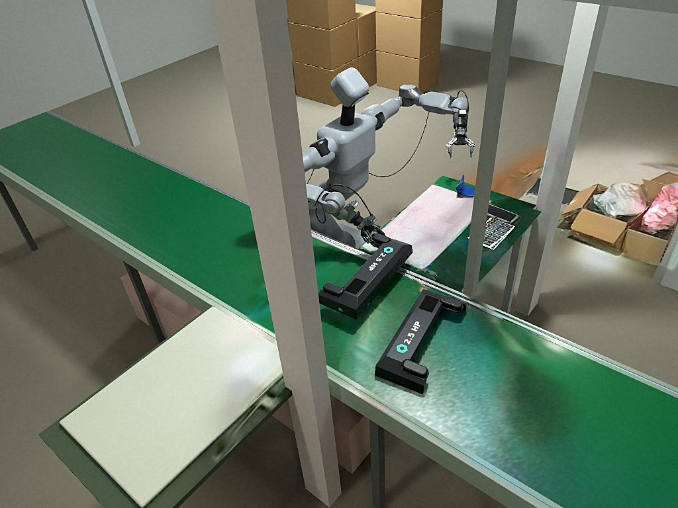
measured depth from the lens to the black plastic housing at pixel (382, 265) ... 2.31 metres
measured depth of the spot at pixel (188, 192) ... 3.14 metres
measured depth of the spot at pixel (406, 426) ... 1.85 metres
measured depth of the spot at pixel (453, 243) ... 2.61 metres
